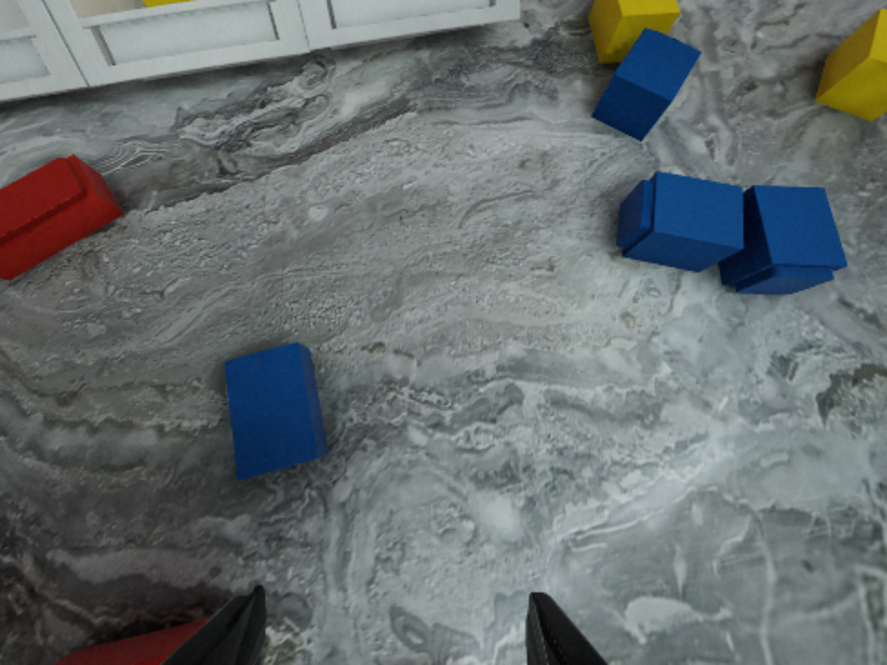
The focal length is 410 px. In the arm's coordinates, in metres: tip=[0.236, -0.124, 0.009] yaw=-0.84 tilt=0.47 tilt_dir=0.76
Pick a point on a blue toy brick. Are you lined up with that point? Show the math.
Blue toy brick: pixel (275, 407)
Going straight down, the gripper lands at: (412, 507)
Error right in the picture: about -0.056 m
Error up in the picture: about 0.041 m
Picture right, in the arm's axes = (cos(yaw), sin(yaw)) = (cos(-0.84), sin(-0.84)) = (0.667, -0.745)
Picture up, in the arm's axes = (-sin(yaw), cos(yaw)) = (0.745, 0.667)
Move = error right * picture right + error up * picture up = -0.056 * (0.667, -0.745) + 0.041 * (0.745, 0.667) = (-0.007, 0.069) m
Goal = tip + move = (0.236, -0.124) + (-0.007, 0.069) = (0.229, -0.055) m
Distance to move = sqrt((-0.007)^2 + 0.069^2) = 0.069 m
Lined up (within 0.02 m)? 0.069 >= 0.02, so no
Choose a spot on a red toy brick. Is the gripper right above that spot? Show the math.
Red toy brick: pixel (48, 202)
Going straight down, the gripper lands at: (412, 507)
Error right in the picture: about -0.179 m
Error up in the picture: about 0.138 m
Picture right, in the arm's axes = (cos(yaw), sin(yaw)) = (cos(-0.84), sin(-0.84)) = (0.667, -0.745)
Picture up, in the arm's axes = (-sin(yaw), cos(yaw)) = (0.745, 0.667)
Move = error right * picture right + error up * picture up = -0.179 * (0.667, -0.745) + 0.138 * (0.745, 0.667) = (-0.017, 0.225) m
Goal = tip + move = (0.236, -0.124) + (-0.017, 0.225) = (0.219, 0.101) m
Distance to move = sqrt((-0.017)^2 + 0.225^2) = 0.226 m
Lined up (within 0.02 m)? 0.226 >= 0.02, so no
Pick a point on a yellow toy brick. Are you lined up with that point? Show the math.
Yellow toy brick: pixel (615, 22)
Going straight down, the gripper lands at: (412, 507)
Error right in the picture: about 0.114 m
Error up in the picture: about 0.248 m
Picture right, in the arm's axes = (cos(yaw), sin(yaw)) = (cos(-0.84), sin(-0.84)) = (0.667, -0.745)
Picture up, in the arm's axes = (-sin(yaw), cos(yaw)) = (0.745, 0.667)
Move = error right * picture right + error up * picture up = 0.114 * (0.667, -0.745) + 0.248 * (0.745, 0.667) = (0.261, 0.080) m
Goal = tip + move = (0.236, -0.124) + (0.261, 0.080) = (0.497, -0.044) m
Distance to move = sqrt(0.261^2 + 0.080^2) = 0.273 m
Lined up (within 0.02 m)? 0.273 >= 0.02, so no
